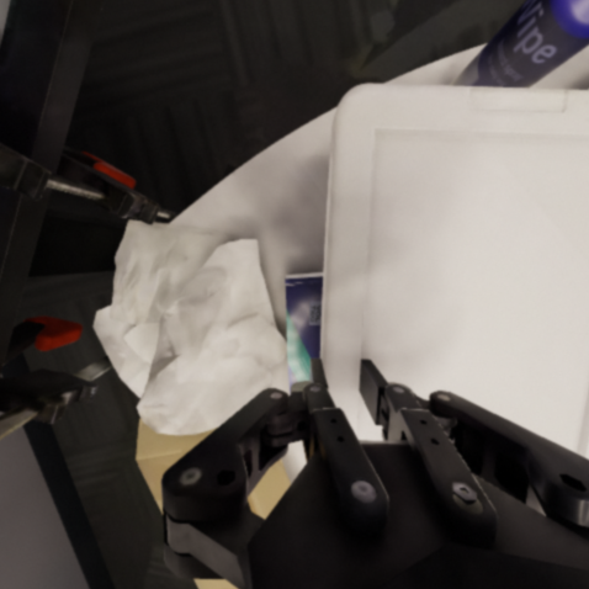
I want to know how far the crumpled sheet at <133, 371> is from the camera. Roughly 317 mm.
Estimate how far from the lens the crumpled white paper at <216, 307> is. The crumpled white paper at <216, 307> sits about 300 mm away.
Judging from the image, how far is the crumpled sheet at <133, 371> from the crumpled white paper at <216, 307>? 136 mm
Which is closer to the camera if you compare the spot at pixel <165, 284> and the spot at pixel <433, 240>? Going with the spot at pixel <433, 240>.
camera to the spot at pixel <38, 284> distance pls Looks like 1030 mm.
